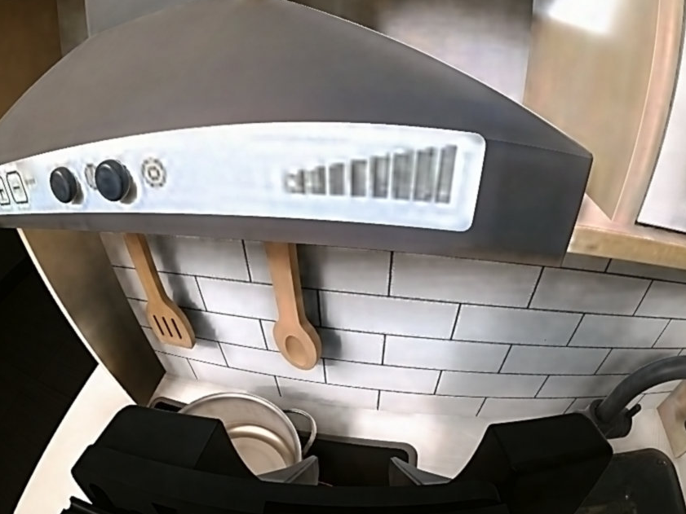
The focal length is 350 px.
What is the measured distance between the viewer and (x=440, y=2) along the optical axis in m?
0.133

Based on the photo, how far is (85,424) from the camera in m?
0.279

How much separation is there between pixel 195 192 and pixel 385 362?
0.223 m

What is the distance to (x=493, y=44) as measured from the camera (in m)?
0.139

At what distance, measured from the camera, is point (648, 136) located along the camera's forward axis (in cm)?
6.1

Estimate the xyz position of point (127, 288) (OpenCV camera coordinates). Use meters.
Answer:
(-0.202, 0.027, 0.280)

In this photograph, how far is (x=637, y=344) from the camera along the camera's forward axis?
21.3cm

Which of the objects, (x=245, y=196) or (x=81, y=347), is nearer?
(x=245, y=196)

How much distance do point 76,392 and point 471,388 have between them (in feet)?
4.164

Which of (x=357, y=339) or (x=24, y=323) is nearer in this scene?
(x=357, y=339)

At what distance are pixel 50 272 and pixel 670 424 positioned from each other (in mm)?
611

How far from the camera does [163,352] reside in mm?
327

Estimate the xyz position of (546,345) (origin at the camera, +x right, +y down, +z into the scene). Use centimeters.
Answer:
(15.8, 6.8, 23.0)

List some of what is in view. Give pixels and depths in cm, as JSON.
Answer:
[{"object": "wooden spoon", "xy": [306, 340], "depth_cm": 23.0}, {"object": "wooden slotted spatula", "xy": [161, 319], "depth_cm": 25.5}]

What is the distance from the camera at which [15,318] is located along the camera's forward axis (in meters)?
1.181

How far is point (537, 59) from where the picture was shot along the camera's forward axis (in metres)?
0.126

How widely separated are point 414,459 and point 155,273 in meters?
0.264

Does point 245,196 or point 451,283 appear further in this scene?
point 451,283
